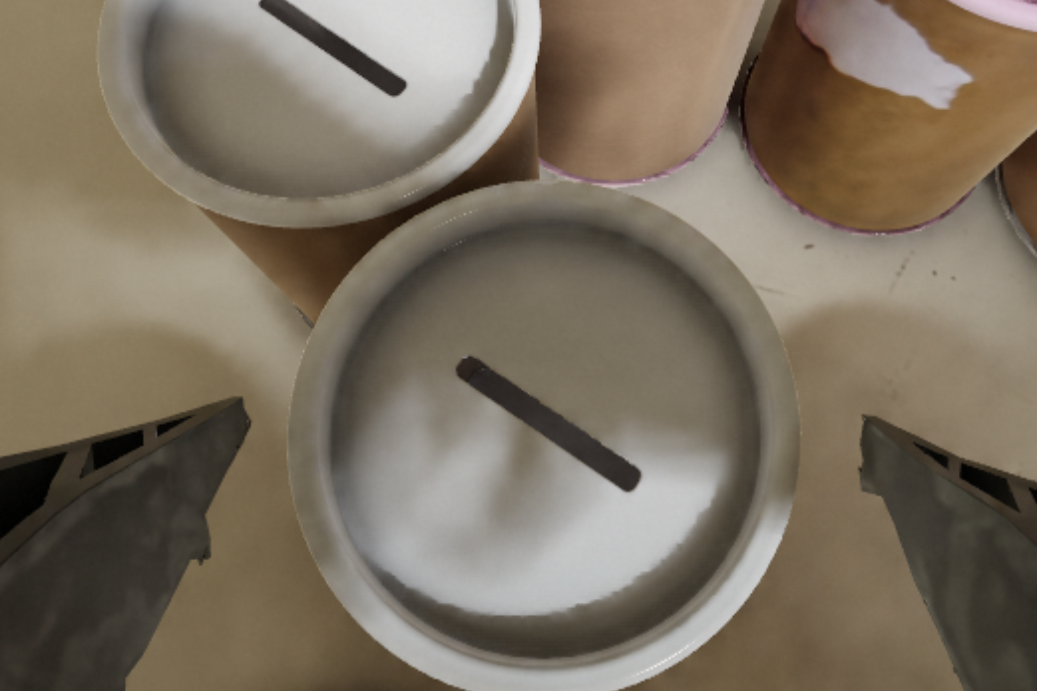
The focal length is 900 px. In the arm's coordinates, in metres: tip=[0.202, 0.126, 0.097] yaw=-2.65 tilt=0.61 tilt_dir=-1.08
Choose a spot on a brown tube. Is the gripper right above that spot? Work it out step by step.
Brown tube: at (920, 106)
Spot straight below the gripper: (554, 467)
Offset right in the picture ≈ 0.073 m
Offset up in the picture ≈ 0.078 m
Picture right, in the arm's axes = (cos(yaw), sin(yaw)) = (cos(-2.65), sin(-2.65)) = (-0.882, -0.472)
Picture up, in the arm's axes = (-sin(yaw), cos(yaw)) = (0.472, -0.882)
Move = offset right × picture right + offset up × picture up = 0.073 × (-0.882, -0.472) + 0.078 × (0.472, -0.882) = (-0.028, -0.103) m
New position = tip + move = (0.202, 0.126) + (-0.028, -0.103) = (0.174, 0.023) m
Length of the move = √((-0.028)² + (-0.103)²) = 0.107 m
Lined up (within 0.02 m)? 0.107 ≥ 0.02, so no
